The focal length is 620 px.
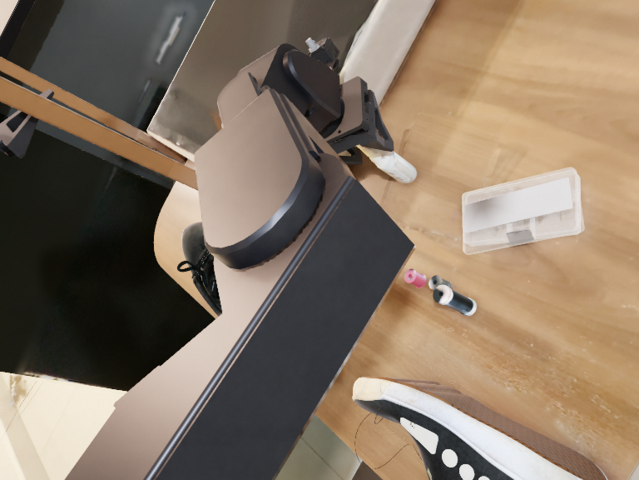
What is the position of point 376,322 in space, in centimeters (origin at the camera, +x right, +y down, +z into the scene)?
(7.2, 10.3, 78.3)

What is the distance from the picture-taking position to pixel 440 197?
0.778 m

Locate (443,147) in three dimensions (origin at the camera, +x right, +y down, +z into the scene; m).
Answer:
(0.159, -0.119, 0.800)

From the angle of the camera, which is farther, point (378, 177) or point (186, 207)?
point (186, 207)

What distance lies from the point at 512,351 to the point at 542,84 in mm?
316

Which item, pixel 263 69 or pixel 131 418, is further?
pixel 263 69

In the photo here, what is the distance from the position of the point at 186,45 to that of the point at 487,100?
117.3 cm

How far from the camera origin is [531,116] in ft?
2.395

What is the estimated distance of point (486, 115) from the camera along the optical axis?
2.531ft

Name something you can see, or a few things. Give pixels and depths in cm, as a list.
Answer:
- clear plastic sewing box (520, 219): 67.1 cm
- large black thread spool (451, 298): 65.9 cm
- white glue bottle (403, 167): 78.6 cm

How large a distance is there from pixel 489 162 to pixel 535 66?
5.02 inches

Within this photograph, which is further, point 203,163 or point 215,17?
point 215,17

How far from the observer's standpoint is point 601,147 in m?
0.663

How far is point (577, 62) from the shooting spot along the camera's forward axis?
28.04 inches

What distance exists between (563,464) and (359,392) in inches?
8.44

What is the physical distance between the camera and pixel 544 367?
2.069 ft

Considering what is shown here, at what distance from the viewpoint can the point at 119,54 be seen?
1.627m

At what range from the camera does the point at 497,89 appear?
2.536ft
